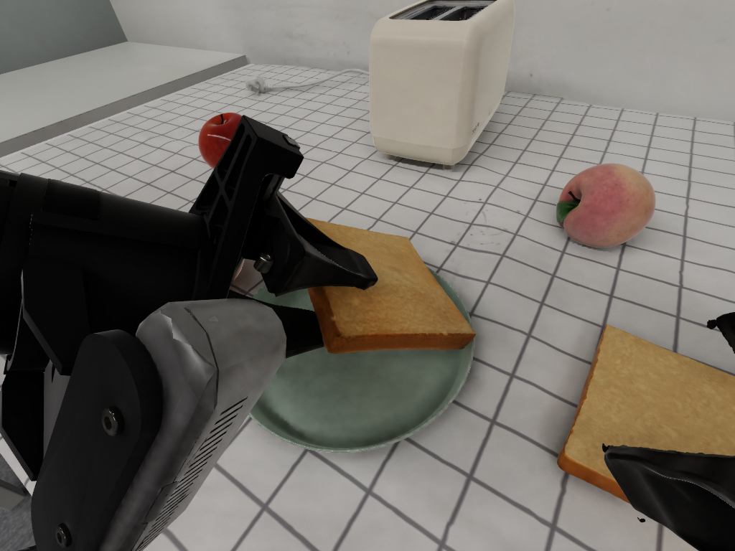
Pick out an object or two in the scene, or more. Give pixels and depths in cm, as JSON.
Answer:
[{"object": "white power cord", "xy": [257, 85], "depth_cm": 74.8}, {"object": "pink peach", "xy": [601, 214], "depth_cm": 31.9}]

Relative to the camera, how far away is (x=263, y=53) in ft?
3.148

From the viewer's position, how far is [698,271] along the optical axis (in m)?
0.327

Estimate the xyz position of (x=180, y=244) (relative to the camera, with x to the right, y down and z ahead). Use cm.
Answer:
(-6.3, -1.0, 12.3)

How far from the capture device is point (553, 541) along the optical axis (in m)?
0.195

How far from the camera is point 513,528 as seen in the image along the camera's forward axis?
201mm

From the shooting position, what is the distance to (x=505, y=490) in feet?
0.701

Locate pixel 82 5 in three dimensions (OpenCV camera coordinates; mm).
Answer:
(-866, -822, 1117)

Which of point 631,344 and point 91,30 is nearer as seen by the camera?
point 631,344

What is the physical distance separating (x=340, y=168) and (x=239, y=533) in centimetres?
42.2

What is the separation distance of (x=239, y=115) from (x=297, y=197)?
0.138 meters

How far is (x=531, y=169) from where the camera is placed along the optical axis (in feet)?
1.553

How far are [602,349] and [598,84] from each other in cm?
55.9

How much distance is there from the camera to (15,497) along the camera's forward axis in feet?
2.992

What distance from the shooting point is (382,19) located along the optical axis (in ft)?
1.345

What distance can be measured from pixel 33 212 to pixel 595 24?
2.448 ft

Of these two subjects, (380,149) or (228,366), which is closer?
(228,366)
